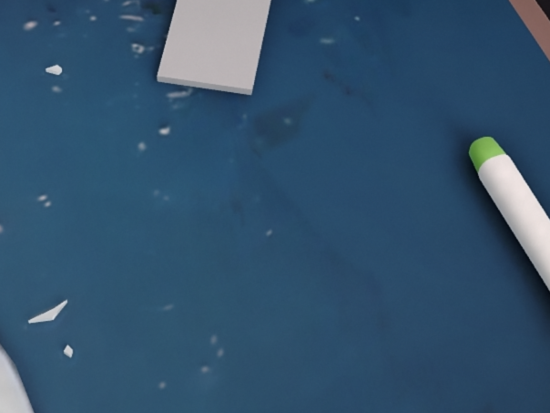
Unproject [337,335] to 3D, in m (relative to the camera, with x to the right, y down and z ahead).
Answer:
(0.020, 0.040, 0.396)

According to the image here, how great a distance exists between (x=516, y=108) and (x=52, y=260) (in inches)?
6.82

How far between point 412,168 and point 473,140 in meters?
0.026

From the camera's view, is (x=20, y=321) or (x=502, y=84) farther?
(x=502, y=84)

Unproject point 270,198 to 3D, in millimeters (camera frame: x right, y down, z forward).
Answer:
(-1, -3, 425)

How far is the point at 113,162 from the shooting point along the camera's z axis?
0.430m

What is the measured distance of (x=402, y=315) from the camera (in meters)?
0.401

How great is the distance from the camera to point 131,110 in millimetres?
444

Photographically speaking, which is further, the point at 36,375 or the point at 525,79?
the point at 525,79

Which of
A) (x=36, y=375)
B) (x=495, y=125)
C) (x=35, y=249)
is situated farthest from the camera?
(x=495, y=125)

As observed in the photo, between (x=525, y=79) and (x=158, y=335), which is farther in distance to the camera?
(x=525, y=79)

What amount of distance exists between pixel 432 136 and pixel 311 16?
6.9cm

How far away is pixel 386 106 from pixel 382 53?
25mm

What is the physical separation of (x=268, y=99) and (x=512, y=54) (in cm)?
9.4

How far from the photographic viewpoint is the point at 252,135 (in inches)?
17.33

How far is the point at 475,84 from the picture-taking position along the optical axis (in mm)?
459

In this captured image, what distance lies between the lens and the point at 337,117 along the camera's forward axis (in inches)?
17.59

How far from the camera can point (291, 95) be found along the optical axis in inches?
17.77

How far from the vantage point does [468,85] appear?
45.8 centimetres

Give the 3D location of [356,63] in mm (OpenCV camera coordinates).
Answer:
(30, -52, 462)

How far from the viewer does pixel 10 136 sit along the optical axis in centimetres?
43.5

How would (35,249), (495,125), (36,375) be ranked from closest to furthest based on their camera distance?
(36,375) < (35,249) < (495,125)

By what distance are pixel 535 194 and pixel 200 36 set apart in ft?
0.437
